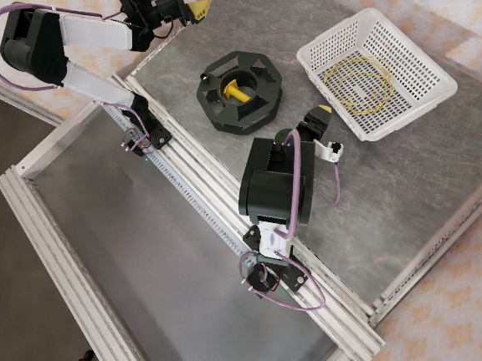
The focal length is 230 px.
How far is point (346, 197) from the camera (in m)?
0.659
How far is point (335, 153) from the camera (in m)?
0.555
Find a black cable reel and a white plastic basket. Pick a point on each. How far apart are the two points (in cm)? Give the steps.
Black cable reel: at (230, 116), depth ≈ 70.1 cm
White plastic basket: at (361, 35), depth ≈ 73.1 cm
Gap across the image ≈ 49.0 cm
Depth gap = 73.1 − 70.1 = 3.0 cm
Distance = √(gap across the image² + depth gap²) = √(49.0² + 3.0²) = 49.1 cm
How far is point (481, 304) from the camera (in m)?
0.420
